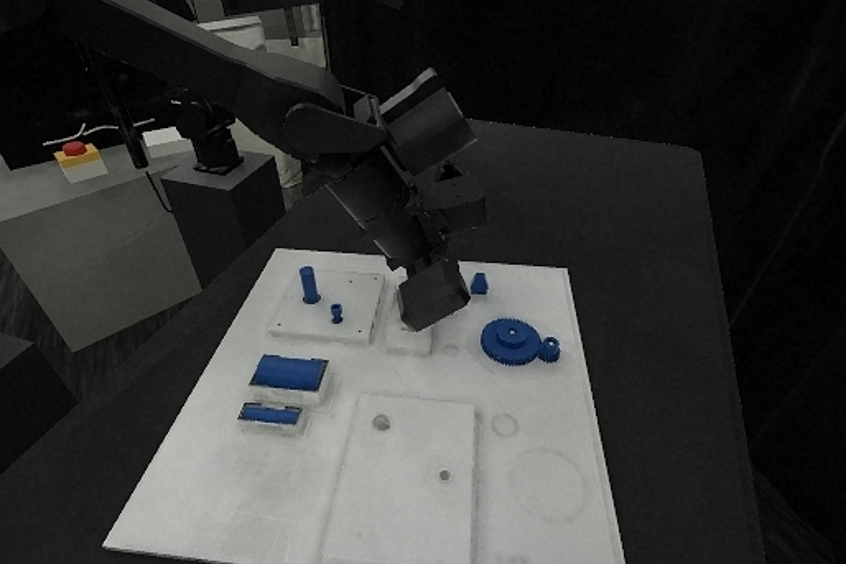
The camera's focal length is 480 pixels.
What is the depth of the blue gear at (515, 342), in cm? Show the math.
Real size ≈ 6.3 cm
Edge pixels: (481, 342), (541, 342)
Size in the image = 541 − 481 = 60 px
Depth = focal length × real size ÷ size in the image = 480 × 6.3 ÷ 60 = 50.4 cm
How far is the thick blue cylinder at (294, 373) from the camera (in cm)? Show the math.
Real size ≈ 6.0 cm
Edge pixels: (257, 370), (320, 376)
Size in the image = √((320 − 257)² + (376 − 370)²) = 63 px
Depth = focal length × real size ÷ size in the image = 480 × 6.0 ÷ 63 = 45.7 cm
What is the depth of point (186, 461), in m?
0.410
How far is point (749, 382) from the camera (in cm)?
122.2
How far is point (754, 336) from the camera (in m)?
1.194
